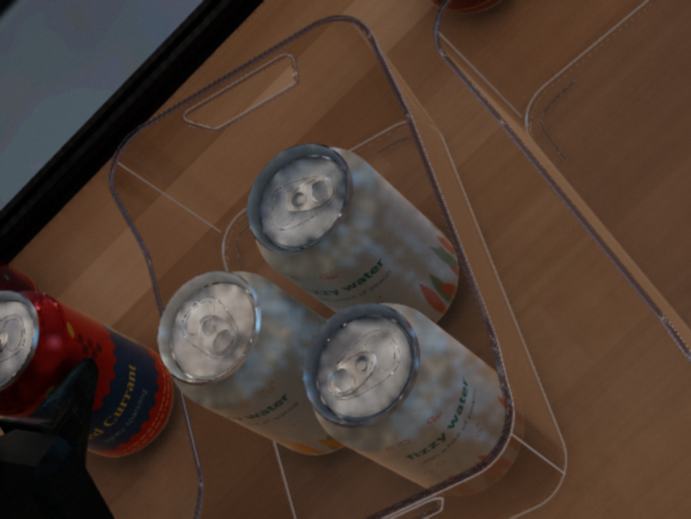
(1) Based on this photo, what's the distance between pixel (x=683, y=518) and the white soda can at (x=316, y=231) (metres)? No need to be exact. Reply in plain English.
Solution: From pixel (x=683, y=518) to the white soda can at (x=316, y=231) it is 0.21 m.
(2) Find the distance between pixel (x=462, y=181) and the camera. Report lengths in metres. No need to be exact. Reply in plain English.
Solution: The distance from the camera to pixel (x=462, y=181) comes out to 0.73 m.
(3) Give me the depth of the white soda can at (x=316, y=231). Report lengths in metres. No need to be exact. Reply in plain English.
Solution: The white soda can at (x=316, y=231) sits 0.61 m from the camera.
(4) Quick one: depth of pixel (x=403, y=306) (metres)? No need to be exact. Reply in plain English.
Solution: Seen from the camera, pixel (x=403, y=306) lies at a depth of 0.59 m.
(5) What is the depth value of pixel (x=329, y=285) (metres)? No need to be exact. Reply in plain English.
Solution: Pixel (x=329, y=285) is at a depth of 0.63 m.
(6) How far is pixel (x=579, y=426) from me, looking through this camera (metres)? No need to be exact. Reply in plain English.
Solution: The estimated depth of pixel (x=579, y=426) from the camera is 0.65 m.
